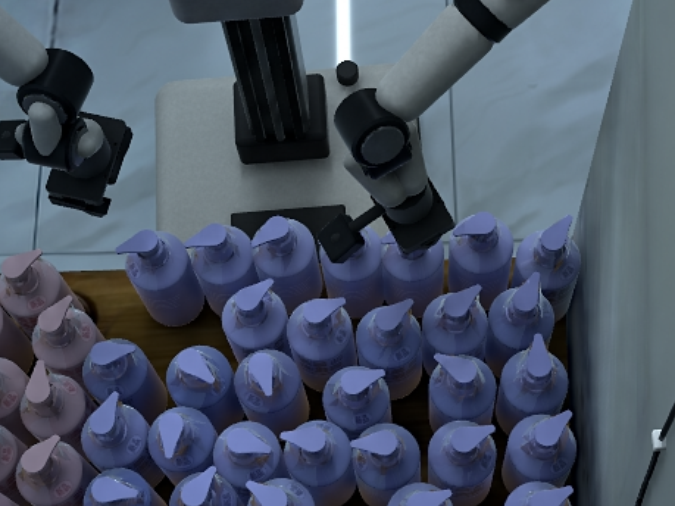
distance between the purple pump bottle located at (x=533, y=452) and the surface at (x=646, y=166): 0.49 m
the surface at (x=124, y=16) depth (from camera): 2.77 m
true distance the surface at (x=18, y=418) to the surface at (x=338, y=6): 1.32 m
